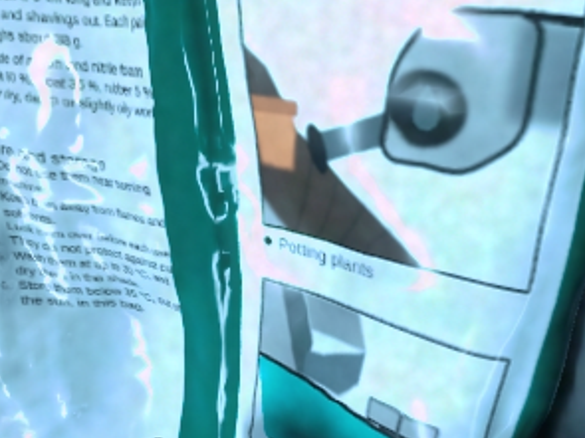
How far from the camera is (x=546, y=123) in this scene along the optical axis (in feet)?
0.235

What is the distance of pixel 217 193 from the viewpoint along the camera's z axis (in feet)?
0.356

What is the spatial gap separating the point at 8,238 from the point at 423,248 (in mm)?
96

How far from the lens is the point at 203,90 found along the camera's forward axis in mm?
102

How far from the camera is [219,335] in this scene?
12.0cm

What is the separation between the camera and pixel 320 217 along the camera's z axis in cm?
9.6

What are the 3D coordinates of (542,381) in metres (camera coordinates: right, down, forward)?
(0.037, 0.024, 0.081)

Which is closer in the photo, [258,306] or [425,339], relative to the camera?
[425,339]

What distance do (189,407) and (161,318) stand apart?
21mm

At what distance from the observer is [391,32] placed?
0.078 m

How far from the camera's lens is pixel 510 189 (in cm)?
7.5

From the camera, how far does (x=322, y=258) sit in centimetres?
9.9

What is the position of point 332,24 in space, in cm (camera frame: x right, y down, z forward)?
(0.6, -2.7, 8.3)

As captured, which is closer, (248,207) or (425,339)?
(425,339)

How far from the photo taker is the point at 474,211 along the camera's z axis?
0.079m

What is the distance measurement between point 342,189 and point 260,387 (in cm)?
4.7

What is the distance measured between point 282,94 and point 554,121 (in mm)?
41

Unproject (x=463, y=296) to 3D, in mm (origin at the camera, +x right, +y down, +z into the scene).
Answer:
(25, 11, 81)
